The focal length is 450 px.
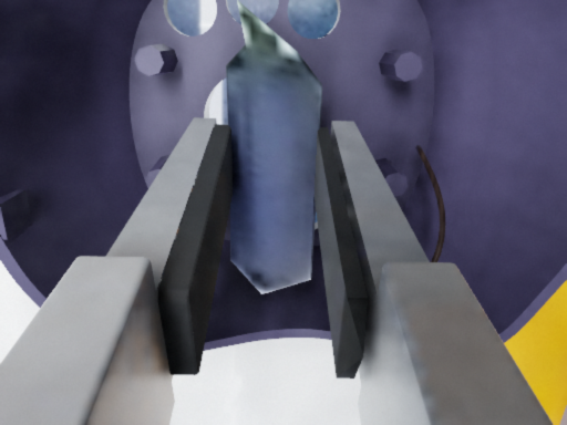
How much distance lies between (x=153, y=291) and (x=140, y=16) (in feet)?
0.241

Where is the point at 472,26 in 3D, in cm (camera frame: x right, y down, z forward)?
(3.8, -3.7, 8.9)

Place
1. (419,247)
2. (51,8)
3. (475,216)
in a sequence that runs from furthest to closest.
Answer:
(475,216) > (51,8) > (419,247)

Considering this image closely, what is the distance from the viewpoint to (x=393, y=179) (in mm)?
95

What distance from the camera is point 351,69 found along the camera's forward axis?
3.86 inches

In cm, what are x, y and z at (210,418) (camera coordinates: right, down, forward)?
(-2.3, 6.5, 14.1)

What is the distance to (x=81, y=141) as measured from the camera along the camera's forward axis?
3.62 inches

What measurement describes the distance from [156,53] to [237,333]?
0.057 metres

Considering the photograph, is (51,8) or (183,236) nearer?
(183,236)

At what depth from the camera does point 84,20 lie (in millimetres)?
83

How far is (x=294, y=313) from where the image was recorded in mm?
97

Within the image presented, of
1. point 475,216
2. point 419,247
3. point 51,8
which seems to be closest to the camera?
point 419,247

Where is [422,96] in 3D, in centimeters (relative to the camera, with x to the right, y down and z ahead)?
(3.1, -2.6, 10.0)

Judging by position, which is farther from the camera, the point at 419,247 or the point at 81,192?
the point at 81,192

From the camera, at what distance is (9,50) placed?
6.7 centimetres

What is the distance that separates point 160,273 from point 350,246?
21 mm

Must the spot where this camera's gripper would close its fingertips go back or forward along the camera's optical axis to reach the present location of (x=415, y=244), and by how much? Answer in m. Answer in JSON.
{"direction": "back", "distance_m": 0.034}

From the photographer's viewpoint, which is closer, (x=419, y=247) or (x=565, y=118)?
(x=419, y=247)

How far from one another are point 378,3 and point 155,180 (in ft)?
0.208

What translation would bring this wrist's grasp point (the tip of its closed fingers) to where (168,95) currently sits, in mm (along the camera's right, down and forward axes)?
(-24, -15, 16)

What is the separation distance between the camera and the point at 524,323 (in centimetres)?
8.0

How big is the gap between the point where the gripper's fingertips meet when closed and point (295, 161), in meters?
0.005

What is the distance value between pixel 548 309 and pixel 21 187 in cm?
13.6

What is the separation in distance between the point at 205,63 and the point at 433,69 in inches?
1.97

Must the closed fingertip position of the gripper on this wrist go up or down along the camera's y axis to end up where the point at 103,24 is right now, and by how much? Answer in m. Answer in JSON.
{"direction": "up", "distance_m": 0.026}

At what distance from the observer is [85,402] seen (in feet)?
0.091

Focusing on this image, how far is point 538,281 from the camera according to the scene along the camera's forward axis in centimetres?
7.9
